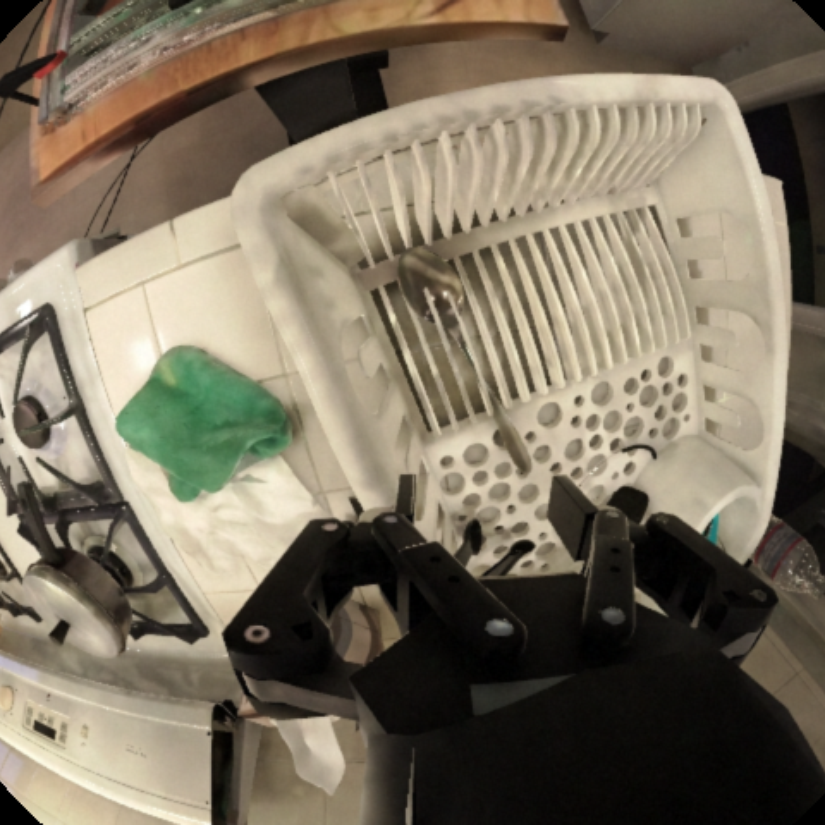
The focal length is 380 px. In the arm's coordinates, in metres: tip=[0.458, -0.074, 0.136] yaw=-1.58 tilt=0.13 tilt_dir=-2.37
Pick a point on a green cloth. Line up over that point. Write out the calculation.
Green cloth: pixel (222, 404)
Going straight down, the gripper lands at: (438, 393)
Offset right in the image ≈ -0.181 m
Offset up in the image ≈ -0.007 m
Image right, in the arm's axes = (cos(yaw), sin(yaw)) = (cos(-1.58), sin(-1.58)) = (-0.009, -1.000)
Image up, in the arm's axes = (-sin(yaw), cos(yaw)) = (1.000, -0.009)
Move = offset right * image right + offset up * image up = -0.181 * (-0.009, -1.000) + (-0.007) * (1.000, -0.009) = (-0.005, 0.181) m
Target = tip + move = (0.458, -0.074) + (-0.005, 0.181) = (0.453, 0.107) m
Distance to move = sqrt((-0.005)^2 + 0.181^2) = 0.181 m
Lined up already (within 0.02 m)? 0.181 >= 0.02, so no
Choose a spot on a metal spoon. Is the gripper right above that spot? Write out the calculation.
Metal spoon: pixel (428, 268)
Going straight down, the gripper lands at: (438, 393)
Offset right in the image ≈ -0.014 m
Offset up in the image ≈ 0.098 m
Image right, in the arm's axes = (cos(yaw), sin(yaw)) = (cos(-1.58), sin(-1.58)) = (-0.009, -1.000)
Image up, in the arm's axes = (-sin(yaw), cos(yaw)) = (1.000, -0.009)
Move = offset right * image right + offset up * image up = -0.014 * (-0.009, -1.000) + 0.098 * (1.000, -0.009) = (0.098, 0.013) m
Target = tip + move = (0.458, -0.074) + (0.098, 0.013) = (0.556, -0.061) m
Distance to move = sqrt(0.098^2 + 0.013^2) = 0.099 m
Lined up (within 0.02 m)? 0.099 >= 0.02, so no
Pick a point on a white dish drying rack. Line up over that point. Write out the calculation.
White dish drying rack: pixel (323, 301)
Going straight down, the gripper lands at: (438, 393)
Offset right in the image ≈ -0.077 m
Offset up in the image ≈ 0.078 m
Image right, in the arm's axes = (cos(yaw), sin(yaw)) = (cos(-1.58), sin(-1.58)) = (-0.009, -1.000)
Image up, in the arm's axes = (-sin(yaw), cos(yaw)) = (1.000, -0.009)
Move = offset right * image right + offset up * image up = -0.077 * (-0.009, -1.000) + 0.078 * (1.000, -0.009) = (0.079, 0.076) m
Target = tip + move = (0.458, -0.074) + (0.079, 0.076) = (0.537, 0.002) m
Distance to move = sqrt(0.079^2 + 0.076^2) = 0.110 m
Lined up already (within 0.02 m)? 0.110 >= 0.02, so no
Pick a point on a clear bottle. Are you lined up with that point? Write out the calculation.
Clear bottle: pixel (798, 574)
Going straight down, the gripper lands at: (438, 393)
Offset right in the image ≈ 0.387 m
Offset up in the image ≈ -0.147 m
Image right, in the arm's axes = (cos(yaw), sin(yaw)) = (cos(-1.58), sin(-1.58)) = (-0.009, -1.000)
Image up, in the arm's axes = (-sin(yaw), cos(yaw)) = (1.000, -0.009)
Move = offset right * image right + offset up * image up = 0.387 * (-0.009, -1.000) + (-0.147) * (1.000, -0.009) = (-0.150, -0.386) m
Target = tip + move = (0.458, -0.074) + (-0.150, -0.386) = (0.308, -0.460) m
Distance to move = sqrt((-0.150)^2 + (-0.386)^2) = 0.414 m
Lined up (within 0.02 m)? 0.414 >= 0.02, so no
